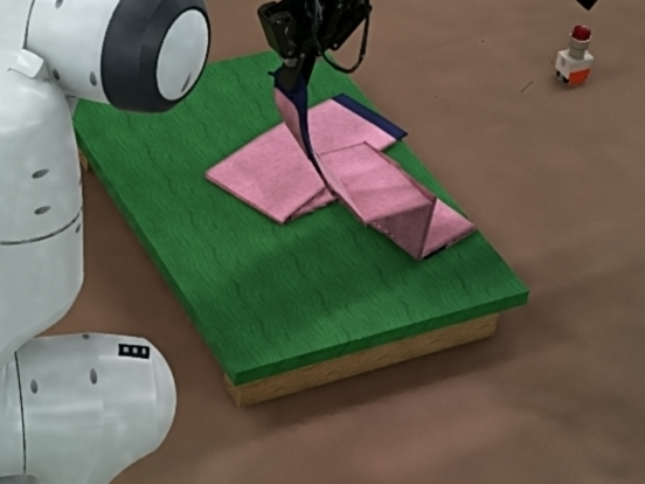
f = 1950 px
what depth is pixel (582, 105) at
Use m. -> Approximately 2.57 metres
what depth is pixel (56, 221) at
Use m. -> Approximately 1.43 metres
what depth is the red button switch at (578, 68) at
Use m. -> Approximately 2.59 metres
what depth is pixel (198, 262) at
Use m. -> Approximately 2.14 metres
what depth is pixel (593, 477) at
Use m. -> Approximately 2.06 metres
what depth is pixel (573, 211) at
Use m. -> Approximately 2.40 metres
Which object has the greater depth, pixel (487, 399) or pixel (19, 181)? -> Pixel (487, 399)
